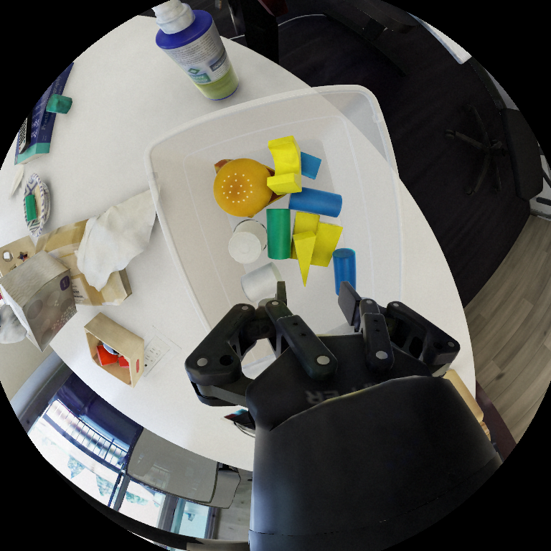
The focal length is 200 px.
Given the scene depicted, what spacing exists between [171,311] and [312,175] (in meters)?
0.307

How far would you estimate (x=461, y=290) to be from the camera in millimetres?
1129

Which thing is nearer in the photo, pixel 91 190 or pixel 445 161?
pixel 91 190

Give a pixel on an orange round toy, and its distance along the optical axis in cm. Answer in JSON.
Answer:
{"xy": [237, 179], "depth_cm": 20.7}

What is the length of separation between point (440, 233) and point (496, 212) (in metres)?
0.755

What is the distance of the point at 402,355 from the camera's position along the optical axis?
7.7 centimetres

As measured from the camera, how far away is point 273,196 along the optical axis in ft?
0.765

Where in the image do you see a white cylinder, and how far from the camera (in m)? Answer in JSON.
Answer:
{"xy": [255, 234], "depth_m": 0.216}

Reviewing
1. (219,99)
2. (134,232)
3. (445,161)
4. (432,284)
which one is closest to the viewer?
(219,99)

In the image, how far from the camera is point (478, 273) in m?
1.066

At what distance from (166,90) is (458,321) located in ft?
2.330

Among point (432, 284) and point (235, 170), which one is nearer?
point (235, 170)

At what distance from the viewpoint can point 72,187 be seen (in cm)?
22.5

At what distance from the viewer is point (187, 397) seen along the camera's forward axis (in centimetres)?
43.2

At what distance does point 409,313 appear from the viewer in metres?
0.106

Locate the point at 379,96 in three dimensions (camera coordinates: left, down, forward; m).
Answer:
(-0.560, -0.961, 0.684)

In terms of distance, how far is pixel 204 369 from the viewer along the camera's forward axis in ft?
0.233

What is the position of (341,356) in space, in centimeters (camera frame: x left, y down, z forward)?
(-2.9, 3.6, 8.1)

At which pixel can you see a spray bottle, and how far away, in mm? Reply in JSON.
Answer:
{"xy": [197, 60], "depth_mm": 97}

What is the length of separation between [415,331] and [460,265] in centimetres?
158.7

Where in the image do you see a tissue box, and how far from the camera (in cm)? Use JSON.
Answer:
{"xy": [54, 286], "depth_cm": 19.6}

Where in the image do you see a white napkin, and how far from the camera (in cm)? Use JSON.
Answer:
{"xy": [105, 257], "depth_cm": 22.3}
